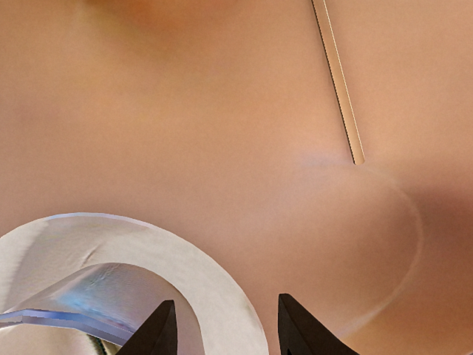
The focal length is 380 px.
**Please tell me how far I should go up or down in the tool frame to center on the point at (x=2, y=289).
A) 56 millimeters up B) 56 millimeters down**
B

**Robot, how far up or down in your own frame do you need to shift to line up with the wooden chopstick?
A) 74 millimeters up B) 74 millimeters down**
A

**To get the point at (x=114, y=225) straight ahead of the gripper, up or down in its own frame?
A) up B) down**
B

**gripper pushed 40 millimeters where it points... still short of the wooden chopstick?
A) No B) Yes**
B

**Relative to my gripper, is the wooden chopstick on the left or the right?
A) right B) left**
A

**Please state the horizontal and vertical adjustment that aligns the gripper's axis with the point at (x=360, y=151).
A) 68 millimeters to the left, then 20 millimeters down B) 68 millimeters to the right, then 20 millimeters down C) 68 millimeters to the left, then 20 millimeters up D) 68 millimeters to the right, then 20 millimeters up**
D

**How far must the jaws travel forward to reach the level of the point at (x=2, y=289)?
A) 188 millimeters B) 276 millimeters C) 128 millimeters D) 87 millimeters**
D

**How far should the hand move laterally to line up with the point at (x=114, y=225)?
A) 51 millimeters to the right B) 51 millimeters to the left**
B

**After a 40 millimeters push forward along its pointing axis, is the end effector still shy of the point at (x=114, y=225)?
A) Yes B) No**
A

